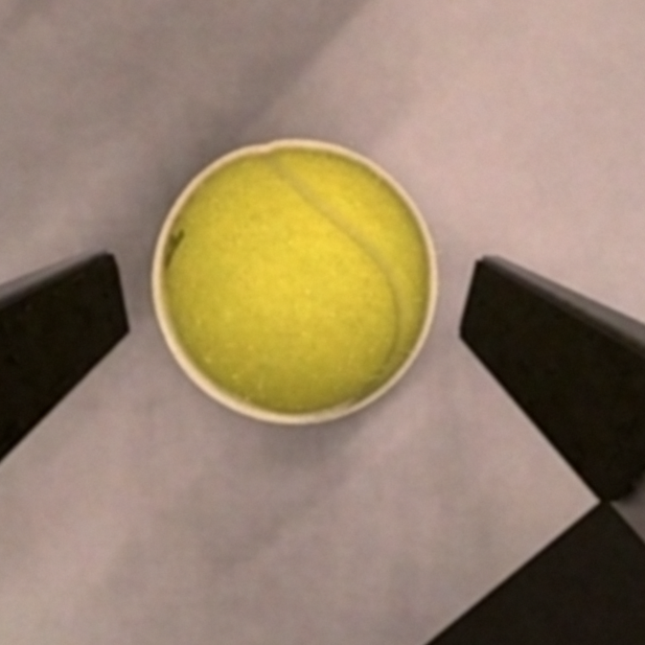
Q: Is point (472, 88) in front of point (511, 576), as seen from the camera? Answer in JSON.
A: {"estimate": true}
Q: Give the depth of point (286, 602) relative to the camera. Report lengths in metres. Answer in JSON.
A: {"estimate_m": 0.132}
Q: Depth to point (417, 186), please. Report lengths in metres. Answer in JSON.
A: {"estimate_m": 0.123}
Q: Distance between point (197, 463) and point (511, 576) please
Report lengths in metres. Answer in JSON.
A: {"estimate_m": 0.356}
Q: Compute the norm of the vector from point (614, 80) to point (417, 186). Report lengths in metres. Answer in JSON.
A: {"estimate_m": 0.077}
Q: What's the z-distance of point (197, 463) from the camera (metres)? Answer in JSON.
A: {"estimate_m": 0.125}
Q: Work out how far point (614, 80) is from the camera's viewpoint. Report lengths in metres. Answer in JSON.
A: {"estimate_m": 0.124}
